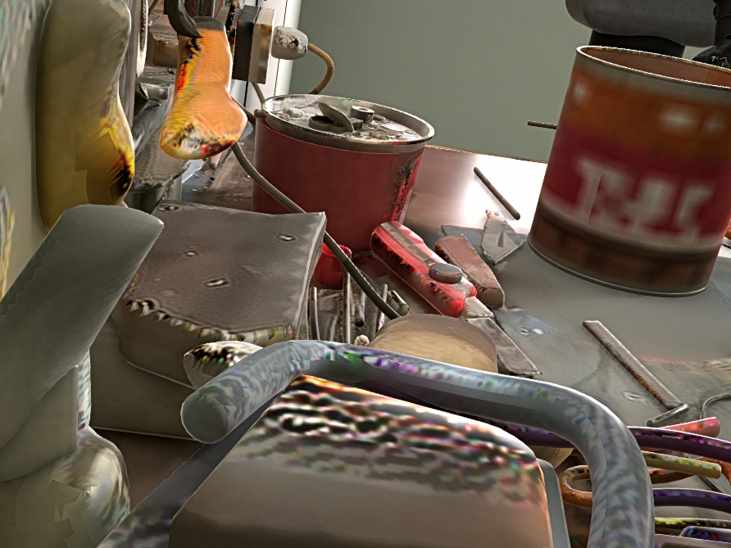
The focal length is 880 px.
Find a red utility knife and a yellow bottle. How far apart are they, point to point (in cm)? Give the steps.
Red utility knife: at (401, 246), depth ~ 62.2 cm
Yellow bottle: at (83, 55), depth ~ 33.7 cm
Gap across the image ~ 16.4 cm
Depth gap = 62.2 - 33.7 = 28.5 cm
Total distance = sqrt(gap across the image**2 + depth gap**2) = sqrt(16.4**2 + 28.5**2) = 32.9 cm
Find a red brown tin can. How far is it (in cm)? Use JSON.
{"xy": [601, 201], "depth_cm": 65.5}
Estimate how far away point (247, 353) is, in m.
0.343
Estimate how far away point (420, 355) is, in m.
0.437
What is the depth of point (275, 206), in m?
0.664
